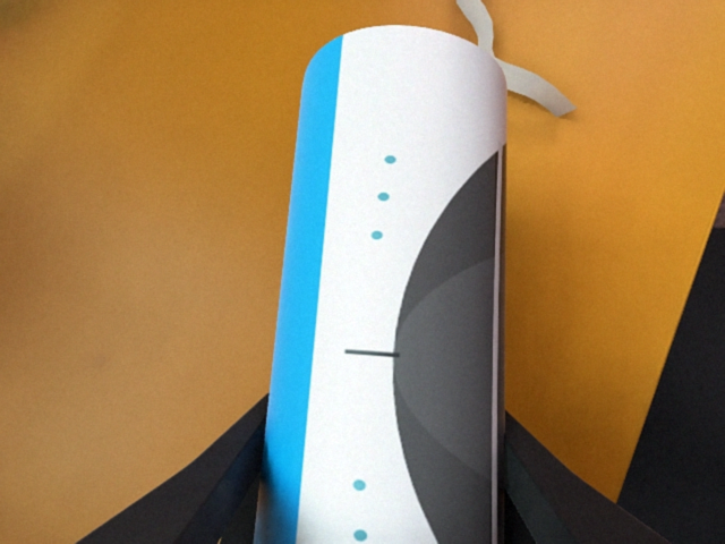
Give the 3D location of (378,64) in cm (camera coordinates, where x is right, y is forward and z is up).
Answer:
(0.3, 8.1, 3.9)

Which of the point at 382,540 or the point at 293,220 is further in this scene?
the point at 293,220

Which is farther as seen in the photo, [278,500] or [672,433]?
[672,433]

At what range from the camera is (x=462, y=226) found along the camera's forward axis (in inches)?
3.06

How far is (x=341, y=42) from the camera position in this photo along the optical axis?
8.6cm

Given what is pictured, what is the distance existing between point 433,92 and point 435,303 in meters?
0.039

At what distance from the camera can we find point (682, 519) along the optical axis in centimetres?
42.1

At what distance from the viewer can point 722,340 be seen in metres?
0.452

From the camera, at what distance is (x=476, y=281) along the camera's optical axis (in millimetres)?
78

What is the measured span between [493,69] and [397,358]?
6.2cm

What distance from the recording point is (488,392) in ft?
0.251

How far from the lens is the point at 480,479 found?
72 mm

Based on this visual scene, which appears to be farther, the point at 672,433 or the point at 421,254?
the point at 672,433

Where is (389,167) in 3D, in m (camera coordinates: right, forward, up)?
(0.005, 0.077, 0.019)

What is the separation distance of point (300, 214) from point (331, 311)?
0.070 feet

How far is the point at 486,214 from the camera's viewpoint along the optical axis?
82 millimetres

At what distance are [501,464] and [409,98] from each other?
68mm
